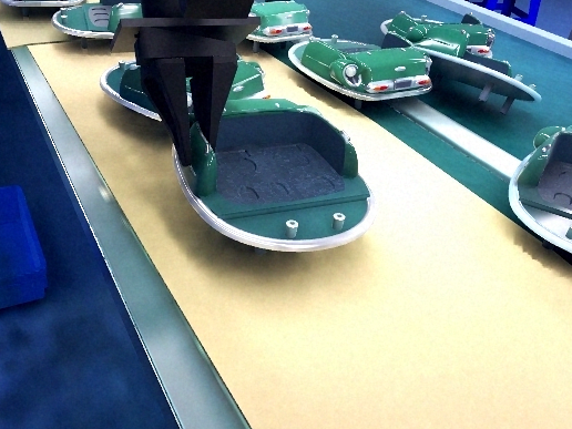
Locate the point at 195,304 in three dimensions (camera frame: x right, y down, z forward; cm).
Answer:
(-6.3, 6.3, 38.8)

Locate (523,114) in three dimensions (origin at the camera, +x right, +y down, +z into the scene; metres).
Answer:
(0.312, -0.131, 0.783)

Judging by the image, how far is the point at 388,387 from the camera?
351mm

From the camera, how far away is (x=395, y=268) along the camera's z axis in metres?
0.448

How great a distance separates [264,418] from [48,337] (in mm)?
1083

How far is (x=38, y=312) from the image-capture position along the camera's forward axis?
130.6cm

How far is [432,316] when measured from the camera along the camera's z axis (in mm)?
408

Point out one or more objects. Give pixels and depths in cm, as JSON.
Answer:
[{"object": "green shell", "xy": [262, 193], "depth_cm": 42.6}]

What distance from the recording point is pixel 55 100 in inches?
25.03

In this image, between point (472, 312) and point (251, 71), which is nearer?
point (472, 312)

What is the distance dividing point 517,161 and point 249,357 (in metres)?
0.410

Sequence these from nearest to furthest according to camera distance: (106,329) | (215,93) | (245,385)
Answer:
(245,385), (215,93), (106,329)

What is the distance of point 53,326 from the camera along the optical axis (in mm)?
1276

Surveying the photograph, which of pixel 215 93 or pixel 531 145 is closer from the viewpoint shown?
pixel 215 93

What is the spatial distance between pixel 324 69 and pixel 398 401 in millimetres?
444

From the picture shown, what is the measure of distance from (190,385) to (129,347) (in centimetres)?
98.9

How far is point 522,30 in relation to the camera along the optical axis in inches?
42.21

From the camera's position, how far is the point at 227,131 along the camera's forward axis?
0.472 meters
